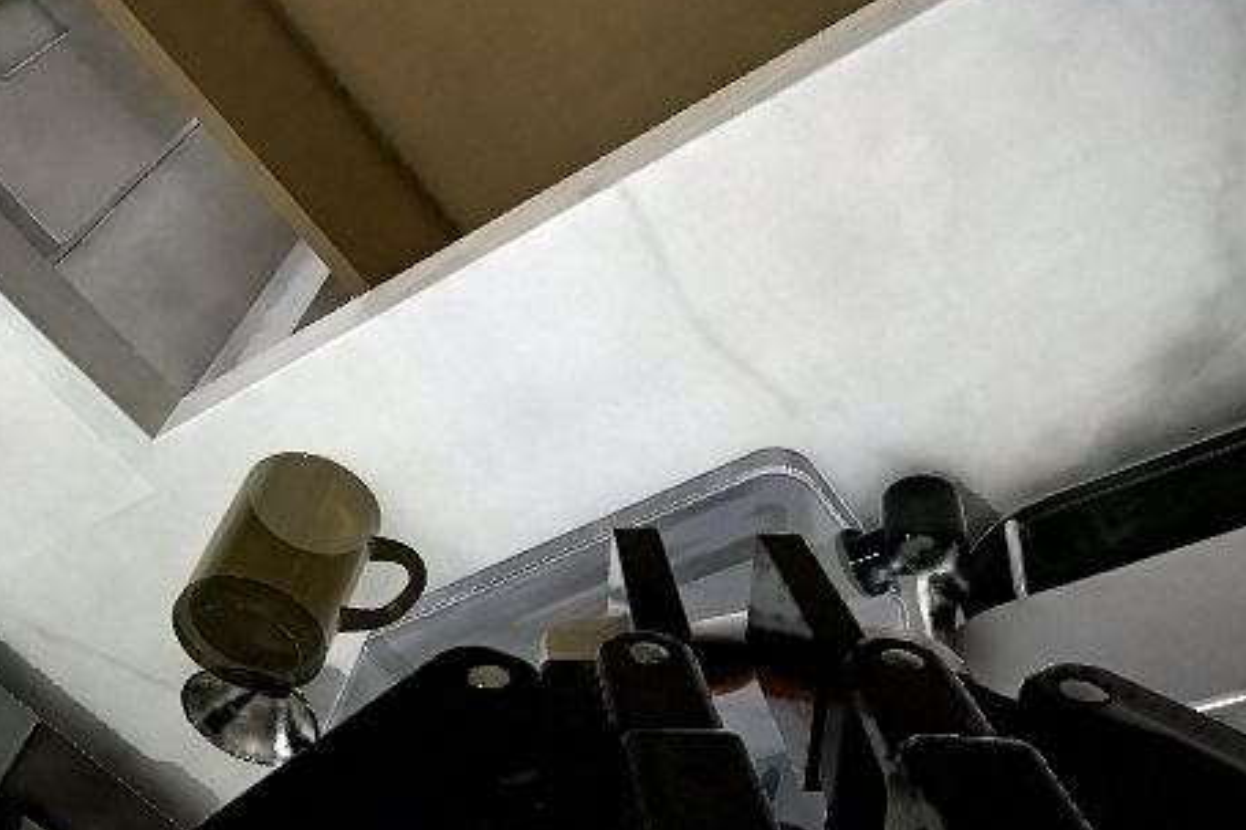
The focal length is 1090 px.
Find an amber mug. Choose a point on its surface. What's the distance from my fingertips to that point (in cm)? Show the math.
Where the fingertips would meet: at (701, 591), depth ~ 17.3 cm
Amber mug: at (280, 612), depth ~ 45.4 cm
Ahead = object depth - fingertip depth = 45.4 - 17.3 = 28.1 cm
Right of the fingertips ~ -12.6 cm
Down from the fingertips ~ 5.7 cm
Total distance = sqrt(ahead**2 + right**2 + down**2) = sqrt(28.1**2 + (-12.6)**2 + 5.7**2) = 31.3 cm
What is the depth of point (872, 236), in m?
0.40
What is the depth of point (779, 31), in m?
0.56
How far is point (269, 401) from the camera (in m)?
0.51
